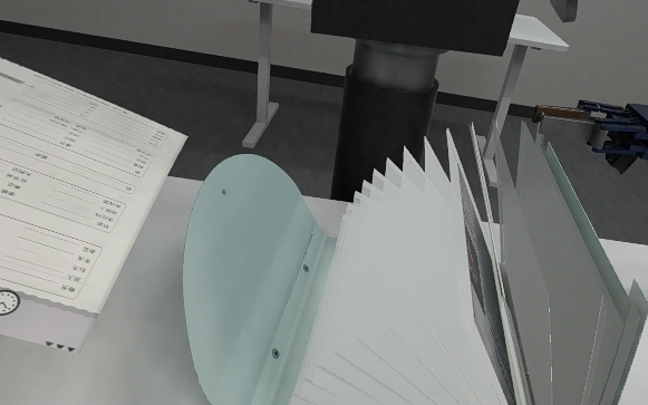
**Camera distance of point (x=104, y=350)? Tell me briefly.**
The camera is 52.7 cm from point (x=104, y=350).

**Judging from the image, how far is the light teal accordion folder near (x=375, y=319) from point (x=480, y=281)? Tell me briefly.**
It's about 12.6 cm.

**distance camera point (x=480, y=281)
Tell me briefly.**
It's roughly 46.4 cm from the lens.

**Depth to point (x=45, y=146), please. Tell me briefly.**
Point (x=45, y=146) sits about 44.9 cm away.

**Guess how far point (x=593, y=132) is from the lens. Tell me briefly.**
About 52.6 cm from the camera.

**what depth is point (x=281, y=177) at
Tell me briefly.**
64.5 cm from the camera.

